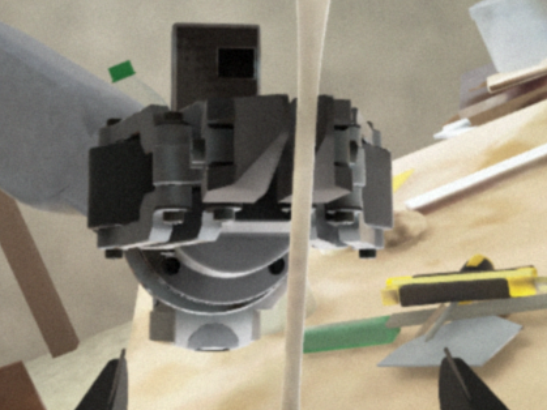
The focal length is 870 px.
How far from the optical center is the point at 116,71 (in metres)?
1.077

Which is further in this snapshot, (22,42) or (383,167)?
(22,42)

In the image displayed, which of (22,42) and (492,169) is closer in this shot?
(22,42)

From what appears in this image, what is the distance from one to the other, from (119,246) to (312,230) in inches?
2.27

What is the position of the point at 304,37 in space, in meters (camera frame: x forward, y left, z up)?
(0.150, -0.005, 0.029)

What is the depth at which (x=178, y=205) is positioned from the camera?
8.42 inches

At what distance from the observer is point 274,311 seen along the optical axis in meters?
0.892

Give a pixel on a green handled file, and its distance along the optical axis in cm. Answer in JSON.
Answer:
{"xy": [376, 328], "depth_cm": 76.5}

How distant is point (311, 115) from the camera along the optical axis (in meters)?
0.154

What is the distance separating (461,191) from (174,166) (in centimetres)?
92.3

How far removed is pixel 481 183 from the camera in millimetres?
1100

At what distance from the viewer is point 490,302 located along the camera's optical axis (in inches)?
28.63

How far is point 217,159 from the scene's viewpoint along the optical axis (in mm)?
184

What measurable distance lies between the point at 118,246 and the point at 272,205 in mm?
46

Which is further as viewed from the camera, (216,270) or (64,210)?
(64,210)

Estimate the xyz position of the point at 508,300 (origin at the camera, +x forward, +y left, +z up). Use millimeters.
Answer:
(717, -191, -78)

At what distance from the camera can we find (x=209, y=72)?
375 mm

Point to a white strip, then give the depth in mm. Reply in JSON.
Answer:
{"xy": [478, 179], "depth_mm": 1105}

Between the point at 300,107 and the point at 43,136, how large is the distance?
313mm
